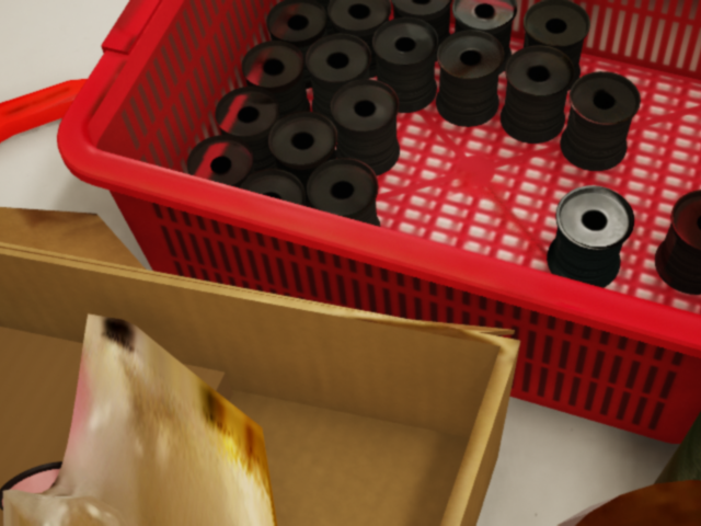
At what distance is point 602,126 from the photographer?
42.6 cm

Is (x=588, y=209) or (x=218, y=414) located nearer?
(x=218, y=414)

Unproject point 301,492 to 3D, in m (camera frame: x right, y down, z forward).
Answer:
(-0.018, 0.084, 0.362)

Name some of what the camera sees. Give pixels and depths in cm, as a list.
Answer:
- spool (412, 60): 45.3 cm

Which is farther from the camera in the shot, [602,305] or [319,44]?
[319,44]

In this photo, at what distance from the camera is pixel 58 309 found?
359 mm

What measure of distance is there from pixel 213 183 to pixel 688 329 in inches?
6.59

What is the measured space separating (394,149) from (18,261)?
0.617 feet

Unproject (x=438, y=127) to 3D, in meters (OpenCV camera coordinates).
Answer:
(0.042, -0.064, 0.471)

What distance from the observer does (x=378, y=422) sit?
0.374 m

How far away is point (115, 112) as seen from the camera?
1.266ft

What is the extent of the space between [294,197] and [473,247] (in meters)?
0.082

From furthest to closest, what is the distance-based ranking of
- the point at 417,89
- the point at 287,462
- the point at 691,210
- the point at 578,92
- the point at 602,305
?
the point at 417,89
the point at 578,92
the point at 691,210
the point at 287,462
the point at 602,305

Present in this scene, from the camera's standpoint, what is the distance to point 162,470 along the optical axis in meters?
0.320

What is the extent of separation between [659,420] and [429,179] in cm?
14.9

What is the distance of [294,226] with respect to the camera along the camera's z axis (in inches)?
13.47

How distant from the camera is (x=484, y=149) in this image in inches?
18.22

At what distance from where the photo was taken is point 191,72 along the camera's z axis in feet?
1.411
